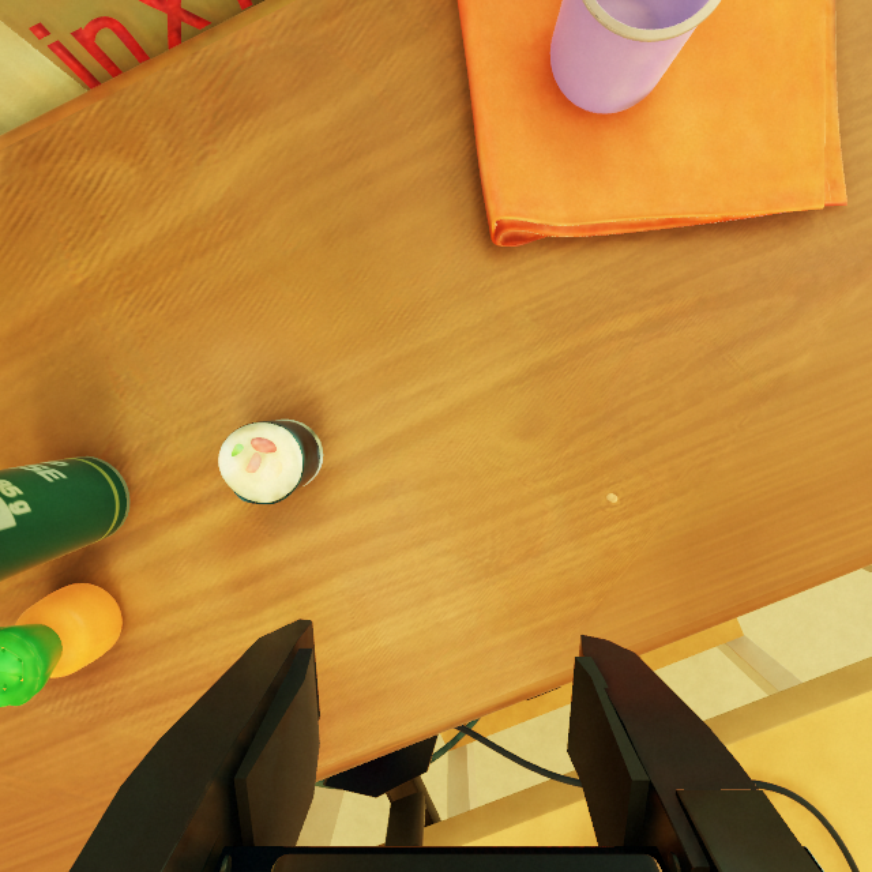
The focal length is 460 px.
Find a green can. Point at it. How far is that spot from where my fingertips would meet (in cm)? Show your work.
Where the fingertips would meet: pixel (445, 676), depth ≈ 10.1 cm
Green can: pixel (32, 503), depth ≈ 16.6 cm
Ahead = object depth - fingertip depth = 16.6 - 10.1 = 6.5 cm
Right of the fingertips ≈ -14.7 cm
Down from the fingertips ≈ -2.9 cm
Distance = √(ahead² + right² + down²) = √(6.5² + (-14.7)² + (-2.9)²) = 16.3 cm
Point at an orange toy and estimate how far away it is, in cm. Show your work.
Pixel: (87, 628)
Opposite edges: (52, 592), (96, 659)
Size in the image = √((96 - 52)² + (659 - 592)²) = 80 px
True size ≈ 3.6 cm
Depth = focal length · true size / size in the image = 460 · 3.6 / 80 = 20.7 cm
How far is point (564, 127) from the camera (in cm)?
18.7
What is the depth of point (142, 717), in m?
0.224
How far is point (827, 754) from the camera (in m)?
0.225
